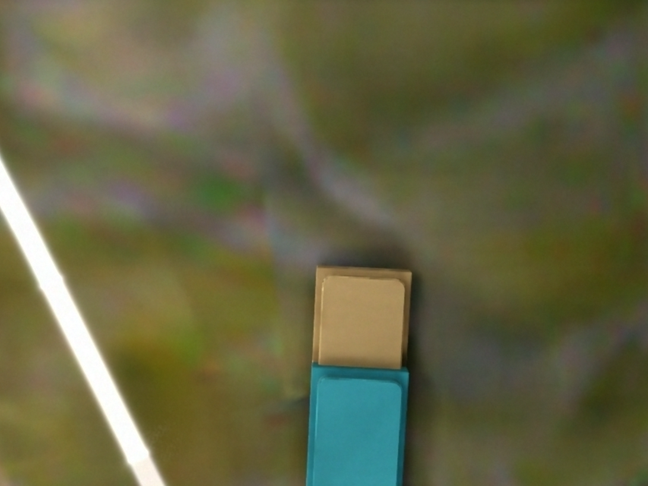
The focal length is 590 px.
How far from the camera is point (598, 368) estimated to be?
10.3 cm

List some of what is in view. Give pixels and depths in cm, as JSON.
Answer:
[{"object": "cyan toy block", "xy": [342, 417], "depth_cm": 9.5}, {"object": "tan toy block", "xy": [359, 316], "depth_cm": 9.7}]

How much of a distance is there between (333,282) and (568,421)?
48mm

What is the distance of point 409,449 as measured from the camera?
104mm

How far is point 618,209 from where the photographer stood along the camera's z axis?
3.95 inches

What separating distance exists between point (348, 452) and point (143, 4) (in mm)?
81

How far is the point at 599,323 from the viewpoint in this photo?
102 millimetres

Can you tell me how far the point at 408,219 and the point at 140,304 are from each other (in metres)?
0.05

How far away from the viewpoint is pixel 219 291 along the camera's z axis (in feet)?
0.34

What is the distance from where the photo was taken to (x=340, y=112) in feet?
0.33

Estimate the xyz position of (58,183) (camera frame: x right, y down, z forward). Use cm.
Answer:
(-4.6, -1.0, 10.1)

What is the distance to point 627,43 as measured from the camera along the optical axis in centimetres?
9.8

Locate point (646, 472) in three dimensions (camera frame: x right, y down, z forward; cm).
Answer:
(5.6, 4.0, 10.4)

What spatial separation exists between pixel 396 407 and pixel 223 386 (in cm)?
3.0

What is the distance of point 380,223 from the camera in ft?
0.33
